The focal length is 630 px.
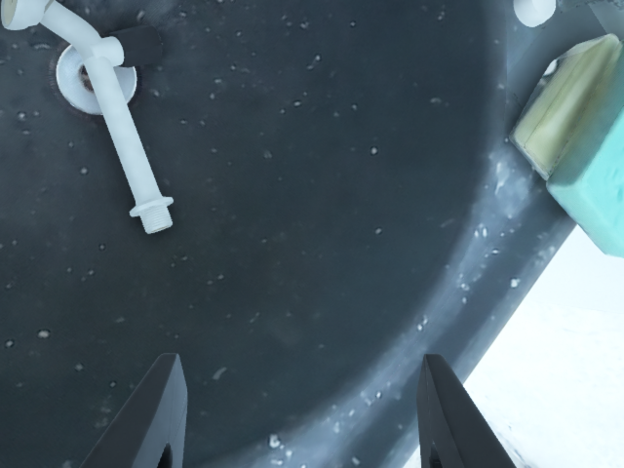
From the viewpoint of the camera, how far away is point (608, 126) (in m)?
0.338

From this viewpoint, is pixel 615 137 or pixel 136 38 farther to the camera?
pixel 136 38

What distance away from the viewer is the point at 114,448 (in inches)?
3.49

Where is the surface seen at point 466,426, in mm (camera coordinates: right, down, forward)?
(23, 29, 93)

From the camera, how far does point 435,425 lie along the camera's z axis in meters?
0.103

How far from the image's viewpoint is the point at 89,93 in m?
0.489

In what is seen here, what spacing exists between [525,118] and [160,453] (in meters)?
0.328

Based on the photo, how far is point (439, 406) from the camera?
100 mm

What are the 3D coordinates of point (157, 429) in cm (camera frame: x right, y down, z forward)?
(-2.4, 3.0, 9.8)

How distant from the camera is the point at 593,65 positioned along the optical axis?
0.369 meters

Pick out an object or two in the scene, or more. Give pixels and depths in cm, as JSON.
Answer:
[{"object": "white tap", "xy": [121, 42], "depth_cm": 46.4}, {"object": "pale green soap bar", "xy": [584, 61], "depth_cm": 36.6}]

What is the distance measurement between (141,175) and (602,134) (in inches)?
11.89

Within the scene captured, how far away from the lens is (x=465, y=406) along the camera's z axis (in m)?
0.098

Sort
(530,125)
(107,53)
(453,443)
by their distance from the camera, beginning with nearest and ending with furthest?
(453,443) < (530,125) < (107,53)

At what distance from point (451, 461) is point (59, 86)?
46.6 centimetres

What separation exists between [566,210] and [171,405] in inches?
12.15

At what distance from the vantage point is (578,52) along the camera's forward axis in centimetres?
37.4

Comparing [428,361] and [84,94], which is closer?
[428,361]
